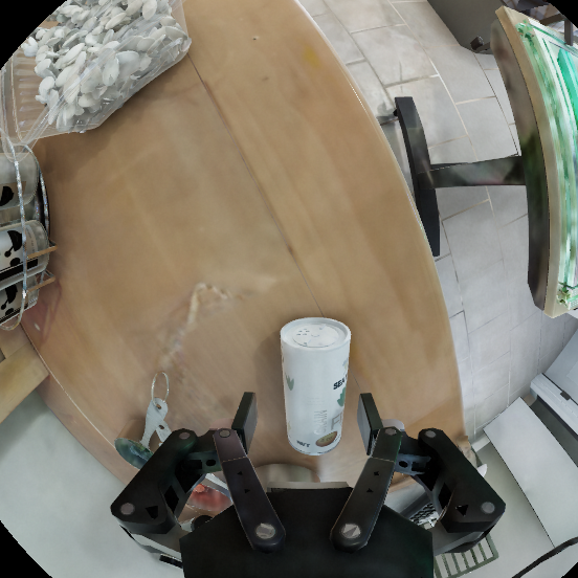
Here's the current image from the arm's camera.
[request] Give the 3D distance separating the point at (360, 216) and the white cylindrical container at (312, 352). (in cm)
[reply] 8.4 cm
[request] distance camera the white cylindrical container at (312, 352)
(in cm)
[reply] 13.1 cm
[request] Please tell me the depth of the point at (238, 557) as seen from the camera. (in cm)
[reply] 4.7 cm
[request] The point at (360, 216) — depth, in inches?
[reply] 5.8 in
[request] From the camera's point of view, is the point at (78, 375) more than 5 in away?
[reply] Yep
